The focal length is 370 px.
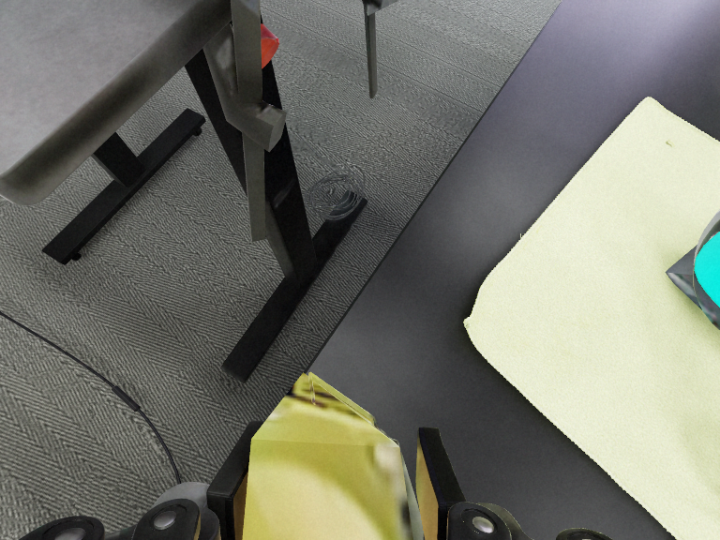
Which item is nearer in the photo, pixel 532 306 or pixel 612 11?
pixel 532 306

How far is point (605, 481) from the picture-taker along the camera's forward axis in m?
0.241

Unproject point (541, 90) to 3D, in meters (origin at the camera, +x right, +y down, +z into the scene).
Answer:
(0.184, -0.182, 0.371)

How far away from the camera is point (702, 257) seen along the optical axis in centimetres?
20.8

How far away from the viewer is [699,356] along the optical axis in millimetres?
270

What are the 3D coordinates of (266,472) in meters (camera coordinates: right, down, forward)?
(-0.024, 0.052, 0.093)

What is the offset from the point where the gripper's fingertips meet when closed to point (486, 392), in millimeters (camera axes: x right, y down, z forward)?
(96, 28, 136)

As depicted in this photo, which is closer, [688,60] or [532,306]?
[532,306]

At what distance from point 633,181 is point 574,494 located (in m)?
0.265

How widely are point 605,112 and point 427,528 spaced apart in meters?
0.414

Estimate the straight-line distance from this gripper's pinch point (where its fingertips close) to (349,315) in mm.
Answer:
157

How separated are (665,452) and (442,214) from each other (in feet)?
0.745

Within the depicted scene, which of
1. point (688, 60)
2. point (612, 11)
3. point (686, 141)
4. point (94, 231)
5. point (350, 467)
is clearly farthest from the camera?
point (94, 231)

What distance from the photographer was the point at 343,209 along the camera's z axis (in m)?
1.076

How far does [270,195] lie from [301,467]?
526 millimetres

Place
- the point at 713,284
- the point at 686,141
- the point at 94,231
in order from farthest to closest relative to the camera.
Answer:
the point at 94,231 → the point at 686,141 → the point at 713,284

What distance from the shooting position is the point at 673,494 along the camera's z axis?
0.775 ft

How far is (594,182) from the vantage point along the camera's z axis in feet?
1.070

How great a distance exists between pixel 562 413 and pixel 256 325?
2.635 feet

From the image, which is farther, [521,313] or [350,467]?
[521,313]

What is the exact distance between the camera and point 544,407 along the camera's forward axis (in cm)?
25.1

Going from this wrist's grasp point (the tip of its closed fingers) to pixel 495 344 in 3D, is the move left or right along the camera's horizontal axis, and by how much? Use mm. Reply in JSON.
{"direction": "right", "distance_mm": 106}

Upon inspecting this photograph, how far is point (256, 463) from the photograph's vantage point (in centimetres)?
9.4

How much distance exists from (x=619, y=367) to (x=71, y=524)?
310 millimetres

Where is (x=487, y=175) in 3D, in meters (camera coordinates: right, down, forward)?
(0.116, -0.085, 0.330)

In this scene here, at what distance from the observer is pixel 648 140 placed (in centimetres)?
34.6

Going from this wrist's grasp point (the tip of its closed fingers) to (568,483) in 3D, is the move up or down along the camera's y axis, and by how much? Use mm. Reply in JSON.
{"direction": "down", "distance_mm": 81}
